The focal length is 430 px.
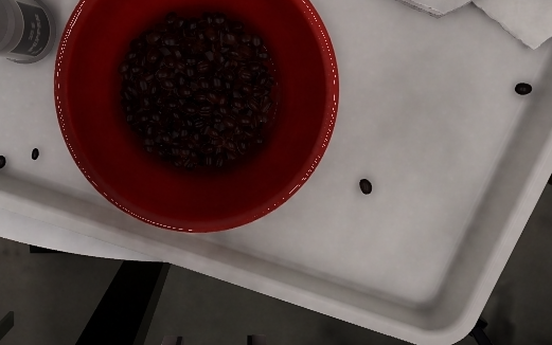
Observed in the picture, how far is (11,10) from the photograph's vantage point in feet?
0.738

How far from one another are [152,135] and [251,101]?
0.070 meters

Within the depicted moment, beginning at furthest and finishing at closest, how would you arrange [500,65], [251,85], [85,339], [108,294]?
[108,294]
[85,339]
[500,65]
[251,85]

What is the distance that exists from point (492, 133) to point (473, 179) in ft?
0.113

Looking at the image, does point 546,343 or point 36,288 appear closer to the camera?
point 36,288

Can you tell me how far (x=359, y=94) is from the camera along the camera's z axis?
0.306 metres

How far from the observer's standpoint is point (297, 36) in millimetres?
256

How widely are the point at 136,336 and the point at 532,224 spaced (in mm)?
1010

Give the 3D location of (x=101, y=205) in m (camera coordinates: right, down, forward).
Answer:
(-0.126, 0.024, 0.300)

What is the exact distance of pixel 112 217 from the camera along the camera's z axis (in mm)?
295

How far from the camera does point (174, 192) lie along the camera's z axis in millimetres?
278

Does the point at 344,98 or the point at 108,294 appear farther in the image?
the point at 108,294

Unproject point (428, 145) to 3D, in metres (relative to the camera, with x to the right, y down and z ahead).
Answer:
(0.107, -0.019, 0.318)

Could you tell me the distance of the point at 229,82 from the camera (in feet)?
0.911

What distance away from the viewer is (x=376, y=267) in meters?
0.335

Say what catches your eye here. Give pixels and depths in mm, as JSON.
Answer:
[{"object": "red bowl", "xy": [126, 169], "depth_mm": 269}]

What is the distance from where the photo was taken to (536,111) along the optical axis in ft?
1.023

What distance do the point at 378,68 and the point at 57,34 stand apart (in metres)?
0.219
